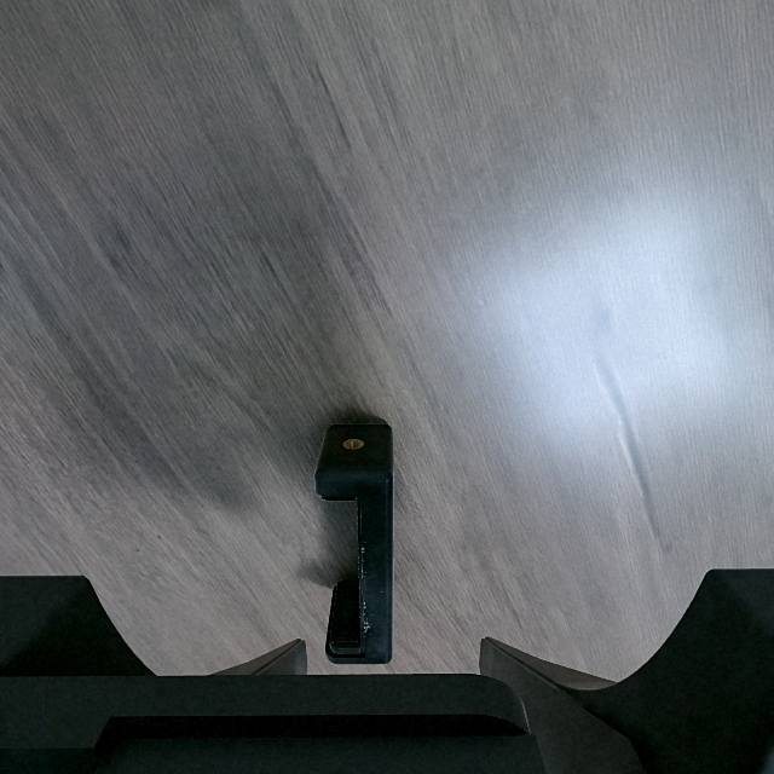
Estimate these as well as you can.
1. Find the gripper displacement, left-right and up-down in the camera view, that aligns it with the black bracket at 347,457. Measure in centimeters.
Correction is 1.4 cm to the left and 4.9 cm up.
2. What's the sideways correction so the jaws line up with pixel 92,249 (centimeters)?
Approximately 9.6 cm to the left.
3. How far does the hand need to go straight ahead to be even with pixel 535,312 (centimeters)?
Close to 5.6 cm.
